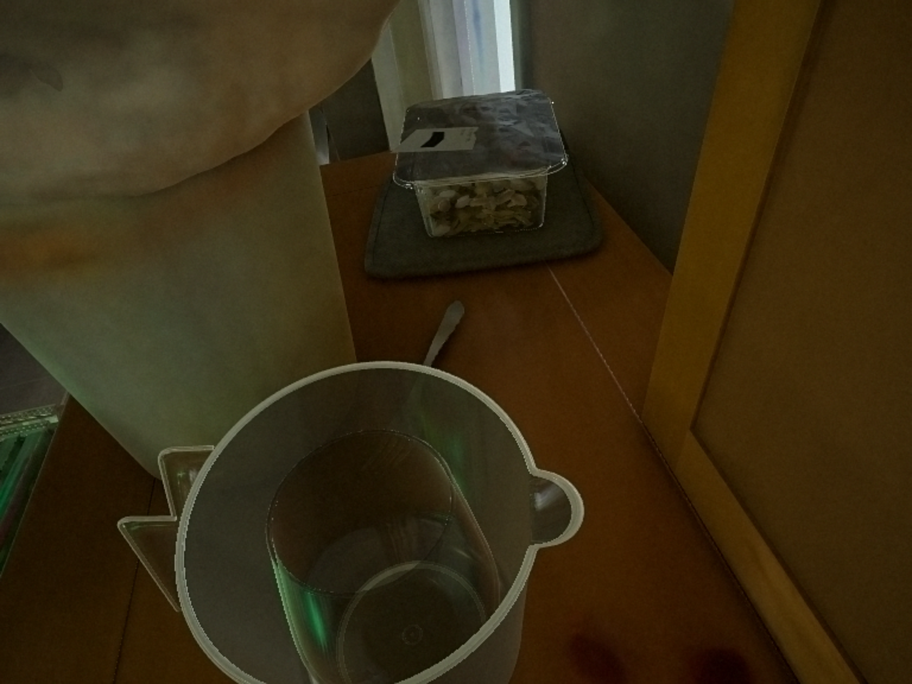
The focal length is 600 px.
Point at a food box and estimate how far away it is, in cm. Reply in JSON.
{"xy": [498, 120], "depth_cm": 53.7}
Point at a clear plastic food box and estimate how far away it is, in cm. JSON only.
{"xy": [445, 214], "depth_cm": 52.1}
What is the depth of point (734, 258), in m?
0.251
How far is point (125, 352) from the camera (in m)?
0.279
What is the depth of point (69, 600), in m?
0.330
